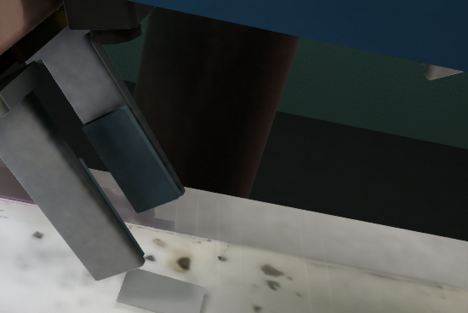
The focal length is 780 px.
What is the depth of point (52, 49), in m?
0.295
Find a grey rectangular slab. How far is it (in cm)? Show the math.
Location: (172, 295)
Opposite edges: (122, 283), (201, 306)
Apparent size = sqrt((201 - 122)^2 + (306 - 283)^2) = 82 px
Physical size ≈ 3.3 cm
Distance = focal length * physical size / apparent size = 780 * 3.3 / 82 = 31.4 cm
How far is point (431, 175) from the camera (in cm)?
190.0
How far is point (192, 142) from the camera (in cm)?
91.1
